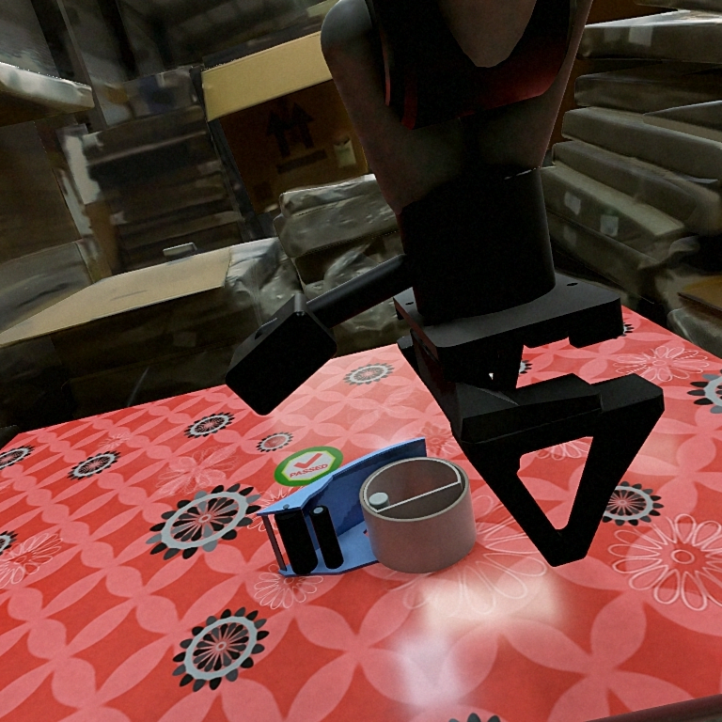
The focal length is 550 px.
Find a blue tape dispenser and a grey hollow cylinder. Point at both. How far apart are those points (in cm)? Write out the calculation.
Blue tape dispenser: pixel (321, 515), depth ≈ 39.8 cm
Grey hollow cylinder: pixel (447, 532), depth ≈ 38.3 cm
Difference in the image plane ≈ 8.9 cm
Depth difference = 39.8 − 38.3 = 1.5 cm
Total distance = √(difference in the image plane² + depth difference²) = √(8.9² + 1.5²) = 9.0 cm
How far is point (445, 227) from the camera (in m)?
0.20
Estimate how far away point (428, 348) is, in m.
0.21
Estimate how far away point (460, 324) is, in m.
0.20
